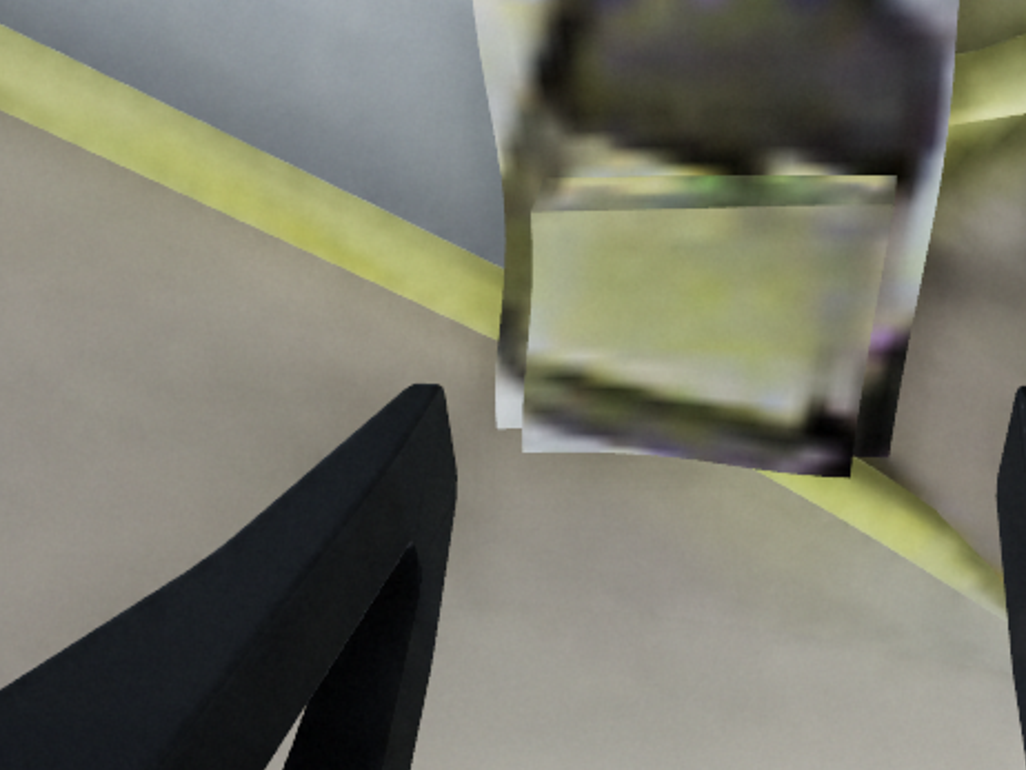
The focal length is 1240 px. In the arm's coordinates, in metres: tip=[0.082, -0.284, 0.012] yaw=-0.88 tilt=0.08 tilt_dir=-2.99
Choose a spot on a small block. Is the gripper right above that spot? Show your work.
Small block: at (780, 83)
Spot straight below the gripper: (730, 365)
Gap right in the image ≈ 0.003 m
Gap up in the image ≈ 0.027 m
Image right, in the arm's axes = (cos(yaw), sin(yaw)) = (cos(-0.88), sin(-0.88)) = (0.637, -0.771)
Image up, in the arm's axes = (-sin(yaw), cos(yaw)) = (0.771, 0.637)
Move = gap right × image right + gap up × image up = 0.003 × (0.637, -0.771) + 0.027 × (0.771, 0.637) = (0.023, 0.015) m
Goal = tip + move = (0.082, -0.284) + (0.023, 0.015) = (0.105, -0.269) m
Length of the move = √(0.023² + 0.015²) = 0.027 m
Lined up (within 0.02 m)? 0.027 ≥ 0.02, so no
